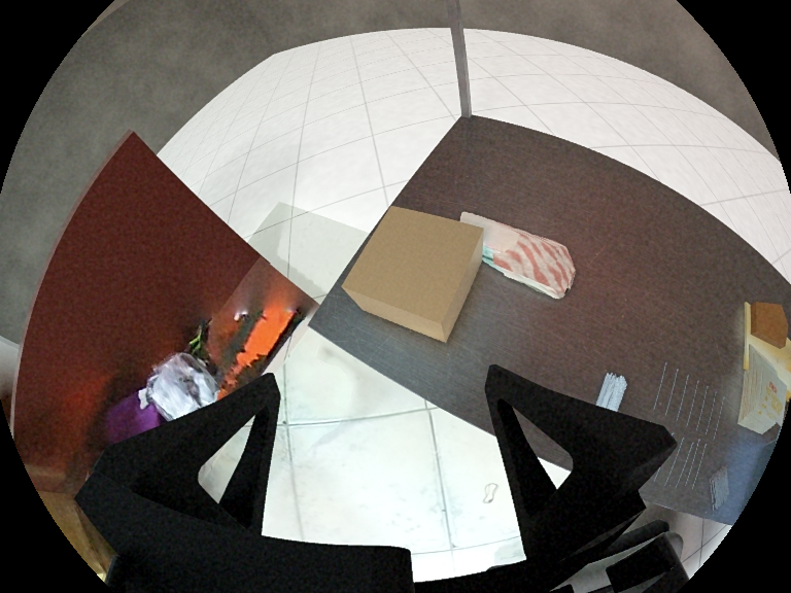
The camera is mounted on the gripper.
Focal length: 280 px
I need to know whether the brown cardboard box at pixel column 445, row 256 is less than 600 mm from the hand's fingertips.
Options: No | Yes
=> Yes
By how much, and which way, is the surface at column 419, row 256 off to the side of the gripper?
Options: left: 74 mm | right: 74 mm
=> right: 74 mm
How far are the gripper fingertips from the surface at column 442, row 239?
Options: 740 mm | 263 mm | 1241 mm | 441 mm
=> 441 mm
In the left-right direction, how far is the surface at column 431, row 294 from the fingers?
Options: left: 87 mm | right: 87 mm
=> right: 87 mm
Along the approach direction, how far must the gripper still advance to reach the surface at column 431, row 294?
Options: 346 mm | 1109 mm | 620 mm | 1985 mm
=> 346 mm
